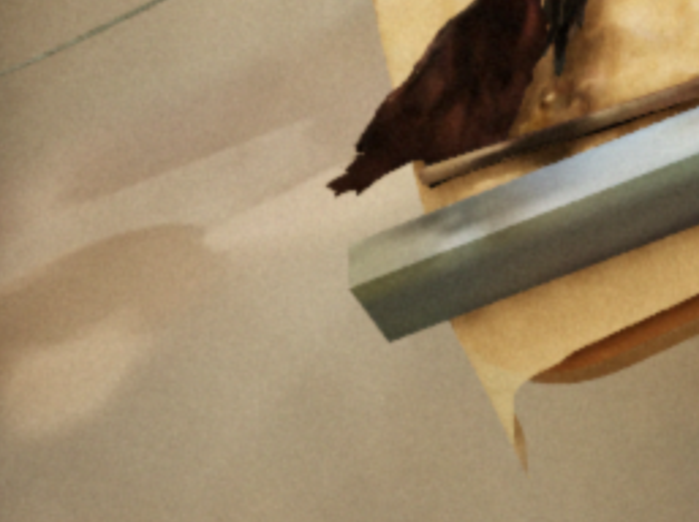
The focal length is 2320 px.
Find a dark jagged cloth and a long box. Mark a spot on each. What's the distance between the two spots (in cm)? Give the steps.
Dark jagged cloth: pixel (471, 53), depth ≈ 227.8 cm
Long box: pixel (616, 175), depth ≈ 205.5 cm
Gap across the image ≈ 17.6 cm
Depth gap = 227.8 - 205.5 = 22.3 cm
Straight-line distance = √(gap across the image² + depth gap²) = √(17.6² + 22.3²) = 28.4 cm
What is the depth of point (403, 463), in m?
3.045
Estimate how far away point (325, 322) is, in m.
3.265
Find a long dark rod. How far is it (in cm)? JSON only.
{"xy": [588, 123], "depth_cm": 219.2}
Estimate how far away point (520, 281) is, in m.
2.112
